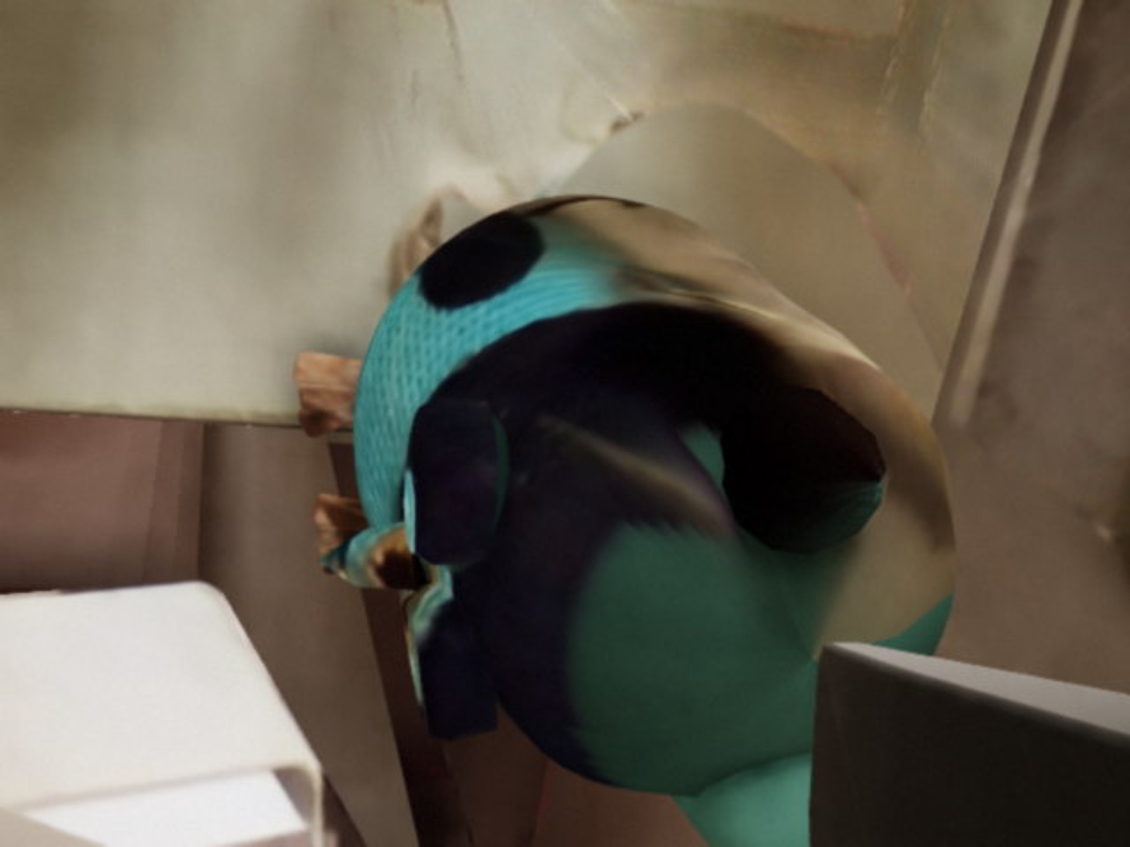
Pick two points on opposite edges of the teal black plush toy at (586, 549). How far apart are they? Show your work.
True size ≈ 10.6 cm
Edge pixels: (465, 737), (763, 277)
Apparent size = sqrt((763 - 465)^2 + (737 - 277)^2) = 548 px
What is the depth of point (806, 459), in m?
0.171
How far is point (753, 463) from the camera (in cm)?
17.9
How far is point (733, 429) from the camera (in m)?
0.187
